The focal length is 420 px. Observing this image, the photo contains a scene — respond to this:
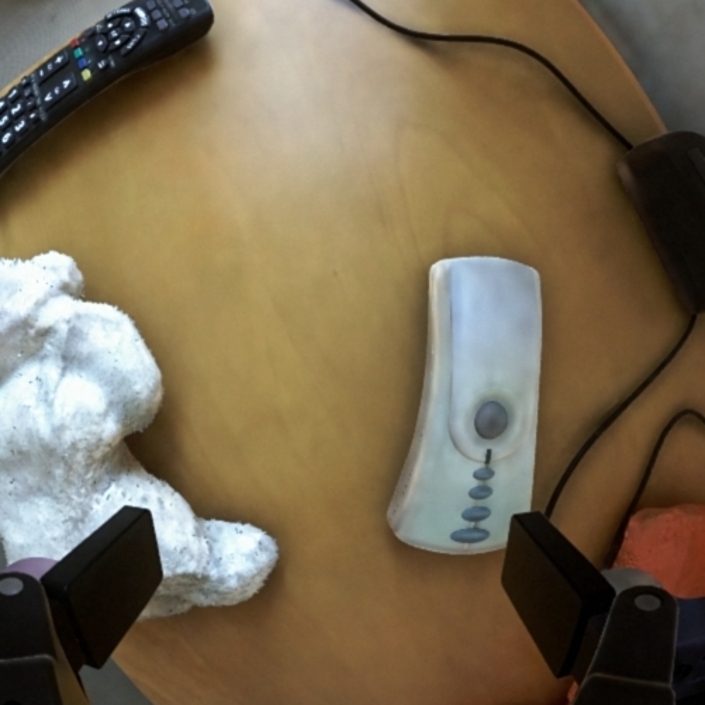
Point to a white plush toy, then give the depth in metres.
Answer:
[78, 369], 0.142 metres

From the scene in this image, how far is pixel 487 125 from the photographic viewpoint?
0.618ft

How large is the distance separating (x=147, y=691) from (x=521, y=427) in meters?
0.283

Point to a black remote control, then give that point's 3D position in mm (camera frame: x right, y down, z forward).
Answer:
[0, 142], at (-194, -112, 155)

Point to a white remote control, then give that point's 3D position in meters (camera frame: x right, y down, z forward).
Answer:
[469, 425], at (0.045, 0.028, 0.158)

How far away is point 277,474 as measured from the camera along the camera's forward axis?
191 millimetres

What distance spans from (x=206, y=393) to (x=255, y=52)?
180mm

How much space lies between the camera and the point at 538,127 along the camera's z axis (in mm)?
189

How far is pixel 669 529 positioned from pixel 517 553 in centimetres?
17.4

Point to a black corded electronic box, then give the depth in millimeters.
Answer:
[663,176], 168 millimeters

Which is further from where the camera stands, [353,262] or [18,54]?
[18,54]

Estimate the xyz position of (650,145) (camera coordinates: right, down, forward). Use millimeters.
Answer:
(155, -104, 162)

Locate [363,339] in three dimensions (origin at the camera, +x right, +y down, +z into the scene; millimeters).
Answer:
(5, -6, 190)

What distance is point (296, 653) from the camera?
195mm

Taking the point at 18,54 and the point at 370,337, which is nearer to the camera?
the point at 370,337

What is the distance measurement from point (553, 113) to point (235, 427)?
23.4 centimetres

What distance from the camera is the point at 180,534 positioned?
15.0 centimetres

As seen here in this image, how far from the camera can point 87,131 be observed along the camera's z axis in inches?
7.10

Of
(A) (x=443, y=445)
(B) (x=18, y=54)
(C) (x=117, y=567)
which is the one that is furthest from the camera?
(B) (x=18, y=54)

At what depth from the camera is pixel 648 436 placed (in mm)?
198

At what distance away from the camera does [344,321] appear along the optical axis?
18.9 cm

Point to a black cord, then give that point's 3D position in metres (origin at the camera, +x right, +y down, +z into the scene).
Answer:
(473,40), at (0.065, -0.163, 0.174)
